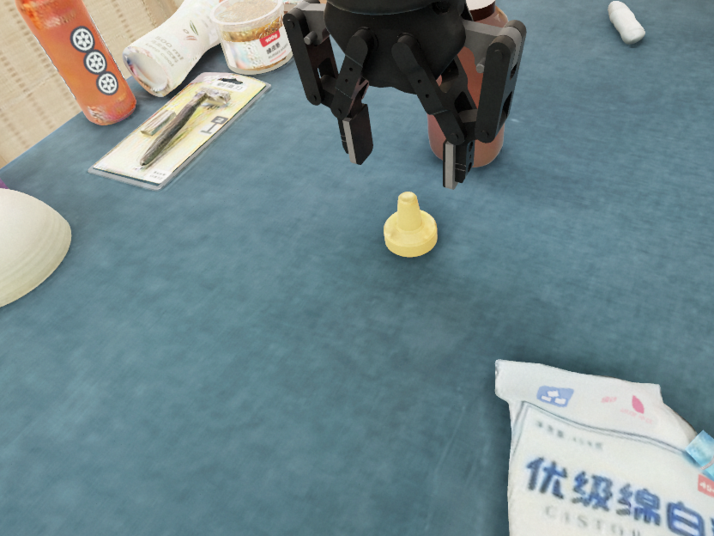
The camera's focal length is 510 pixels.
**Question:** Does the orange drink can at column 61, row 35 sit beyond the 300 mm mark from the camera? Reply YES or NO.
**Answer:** YES.

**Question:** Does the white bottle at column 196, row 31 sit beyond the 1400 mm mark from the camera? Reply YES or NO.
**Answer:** NO.

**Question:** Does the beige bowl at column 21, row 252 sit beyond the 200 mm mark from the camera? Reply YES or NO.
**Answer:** YES.

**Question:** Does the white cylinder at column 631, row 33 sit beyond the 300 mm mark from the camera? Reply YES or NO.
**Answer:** YES.

